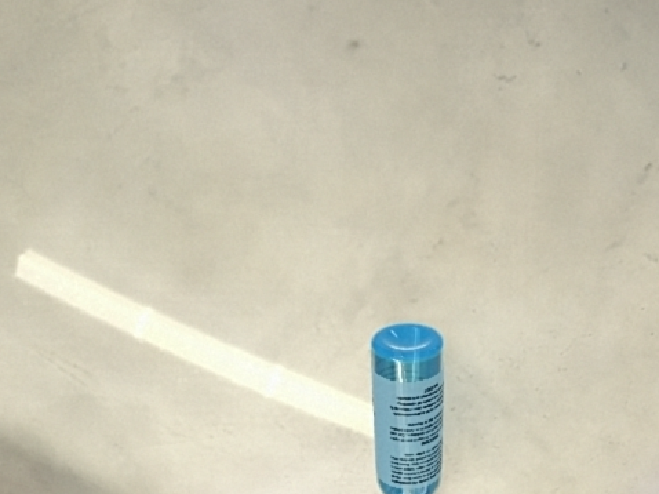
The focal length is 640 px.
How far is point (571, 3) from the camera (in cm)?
23.3
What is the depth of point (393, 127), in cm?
25.0
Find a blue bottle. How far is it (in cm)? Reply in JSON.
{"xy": [403, 349], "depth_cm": 25.4}
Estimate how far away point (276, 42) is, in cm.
23.8
